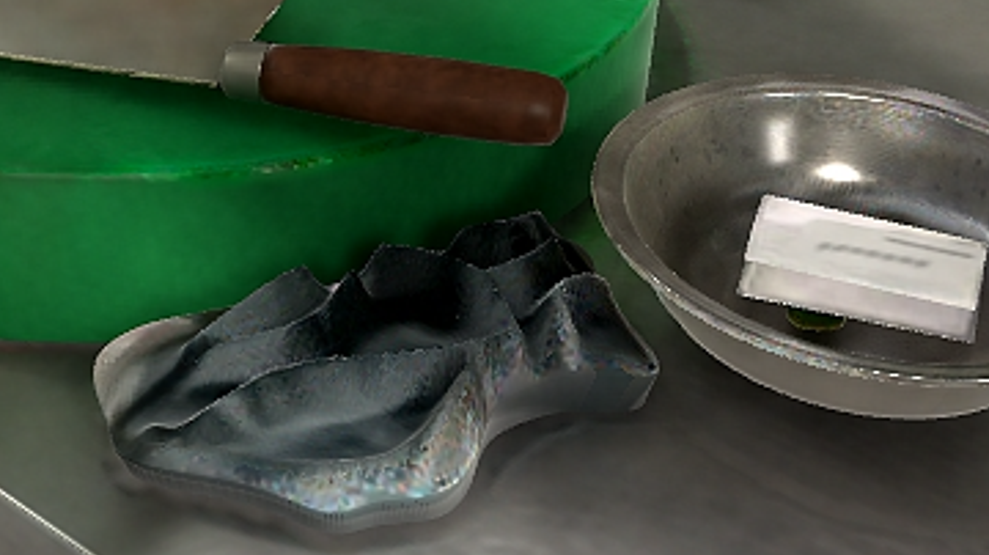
[request] Report the longest visible dimension of the dark grey cloth.
[reply] 0.165 m.
[request] Would the dark grey cloth make it through a 0.05 m-wide passage?
[reply] No.
[request] What is the depth value of the silver cleaver?
[reply] 0.574 m.
